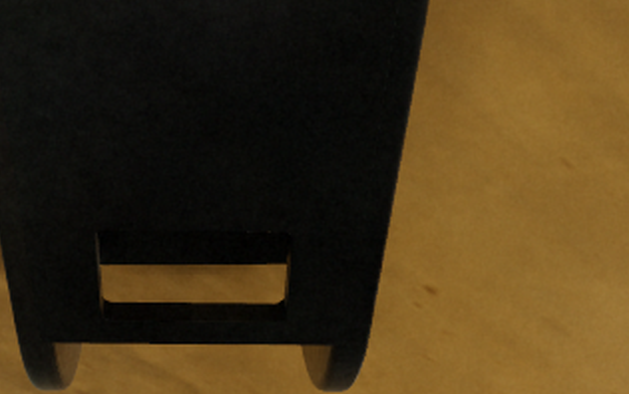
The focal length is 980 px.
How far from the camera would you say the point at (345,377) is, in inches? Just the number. 5.1
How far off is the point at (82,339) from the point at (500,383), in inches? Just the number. 4.4
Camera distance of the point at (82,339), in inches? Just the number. 4.6
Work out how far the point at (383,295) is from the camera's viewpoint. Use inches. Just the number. 7.3
